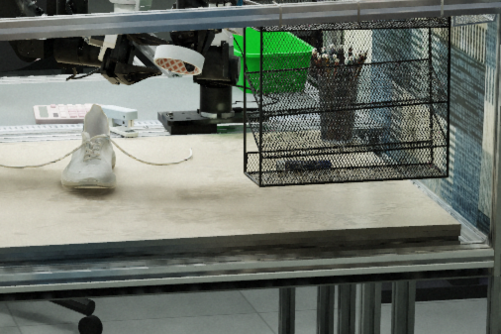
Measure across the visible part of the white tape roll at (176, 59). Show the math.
Actual span: about 8.5 cm
Edge pixels: (155, 54), (202, 65)
Span in the image = sqrt((202 - 155)^2 + (65 - 54)^2) = 48 px
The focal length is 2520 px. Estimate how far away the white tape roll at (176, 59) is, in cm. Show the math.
Distance = focal length * actual span / span in the image = 2520 * 8.5 / 48 = 446.2 cm
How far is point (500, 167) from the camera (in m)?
4.12
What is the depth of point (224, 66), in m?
4.76
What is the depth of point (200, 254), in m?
4.10
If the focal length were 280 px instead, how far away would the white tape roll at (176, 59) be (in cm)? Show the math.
Distance = focal length * actual span / span in the image = 280 * 8.5 / 48 = 49.6 cm
